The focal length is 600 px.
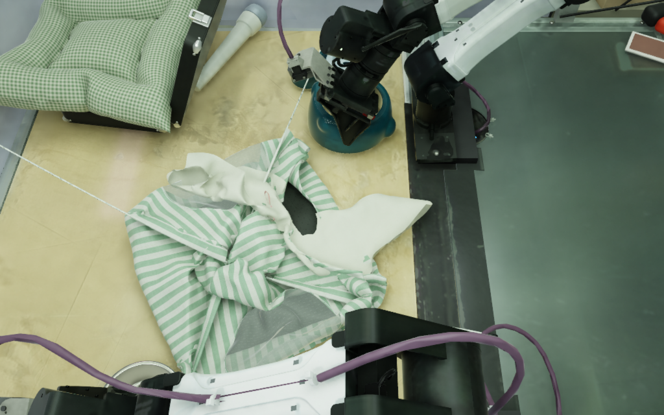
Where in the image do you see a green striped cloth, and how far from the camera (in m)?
(262, 231), 0.930 m

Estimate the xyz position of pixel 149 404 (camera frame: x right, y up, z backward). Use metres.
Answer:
(-0.157, -0.170, -0.519)

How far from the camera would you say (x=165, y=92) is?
1.032m

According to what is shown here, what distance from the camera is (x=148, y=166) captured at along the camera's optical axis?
3.543 ft

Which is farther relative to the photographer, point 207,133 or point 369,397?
point 207,133

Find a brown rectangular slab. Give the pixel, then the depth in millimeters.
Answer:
(656, 49), 1195 millimeters

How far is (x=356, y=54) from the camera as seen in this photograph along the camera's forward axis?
0.887 metres

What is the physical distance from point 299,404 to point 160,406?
150mm

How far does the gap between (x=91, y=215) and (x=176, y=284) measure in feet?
0.797

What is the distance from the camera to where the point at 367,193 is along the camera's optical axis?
3.406 ft

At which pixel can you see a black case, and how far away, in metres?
[201,23], 0.945 metres

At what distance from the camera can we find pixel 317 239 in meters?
0.964

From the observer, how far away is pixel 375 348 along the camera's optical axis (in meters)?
0.425

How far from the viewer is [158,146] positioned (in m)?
1.105

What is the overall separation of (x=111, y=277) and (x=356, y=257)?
1.282 feet

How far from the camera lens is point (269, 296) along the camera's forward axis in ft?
2.920

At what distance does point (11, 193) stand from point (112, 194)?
179mm

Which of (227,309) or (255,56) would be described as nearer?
(227,309)

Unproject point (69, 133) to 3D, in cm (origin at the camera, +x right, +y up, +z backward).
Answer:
(-49.1, 13.9, -112.7)

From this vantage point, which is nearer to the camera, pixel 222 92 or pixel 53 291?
pixel 53 291
